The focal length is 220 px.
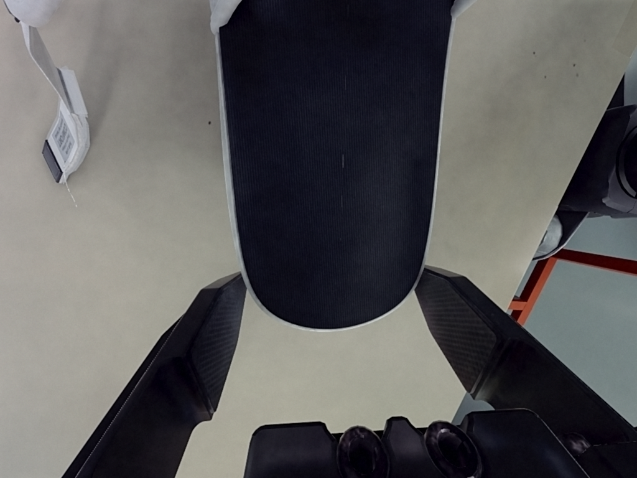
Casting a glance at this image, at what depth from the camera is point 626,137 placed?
0.259m

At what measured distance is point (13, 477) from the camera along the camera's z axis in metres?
0.196

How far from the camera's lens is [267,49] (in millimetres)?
73

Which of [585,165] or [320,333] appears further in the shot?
[585,165]

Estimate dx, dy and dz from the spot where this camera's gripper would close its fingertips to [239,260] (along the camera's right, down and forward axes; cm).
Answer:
(-3.7, -0.6, -2.3)

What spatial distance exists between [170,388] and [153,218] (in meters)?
0.162

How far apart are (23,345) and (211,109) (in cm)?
24.9

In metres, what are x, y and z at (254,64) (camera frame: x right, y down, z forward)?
(-0.022, -0.059, 0.073)

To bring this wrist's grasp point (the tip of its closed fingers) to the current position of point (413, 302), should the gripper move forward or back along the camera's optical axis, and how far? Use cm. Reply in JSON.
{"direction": "forward", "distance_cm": 9.6}

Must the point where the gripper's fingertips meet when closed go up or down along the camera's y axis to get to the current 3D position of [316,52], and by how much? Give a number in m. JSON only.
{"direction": "up", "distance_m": 0.079}

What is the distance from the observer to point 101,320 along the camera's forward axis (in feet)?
0.592

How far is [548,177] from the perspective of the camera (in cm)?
19.1

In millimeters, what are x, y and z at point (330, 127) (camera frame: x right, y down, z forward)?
(4, -40, 78)

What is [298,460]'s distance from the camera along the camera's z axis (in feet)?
0.074

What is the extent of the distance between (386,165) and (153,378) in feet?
0.300

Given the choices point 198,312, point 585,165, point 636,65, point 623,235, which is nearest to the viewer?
point 198,312

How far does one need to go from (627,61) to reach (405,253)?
0.288 metres

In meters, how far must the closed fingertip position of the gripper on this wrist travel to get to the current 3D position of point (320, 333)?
0.119

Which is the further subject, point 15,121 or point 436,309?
point 15,121

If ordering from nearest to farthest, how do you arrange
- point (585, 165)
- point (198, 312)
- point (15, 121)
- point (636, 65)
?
point (198, 312) < point (15, 121) < point (585, 165) < point (636, 65)

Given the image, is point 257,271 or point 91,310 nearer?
point 257,271

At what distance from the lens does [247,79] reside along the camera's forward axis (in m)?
0.073

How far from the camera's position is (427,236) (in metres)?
0.085

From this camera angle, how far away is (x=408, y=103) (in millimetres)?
80

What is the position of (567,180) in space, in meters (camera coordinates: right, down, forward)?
(0.222, -0.052, 0.192)

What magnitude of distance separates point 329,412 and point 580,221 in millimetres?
433

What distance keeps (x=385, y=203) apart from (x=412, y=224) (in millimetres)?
14
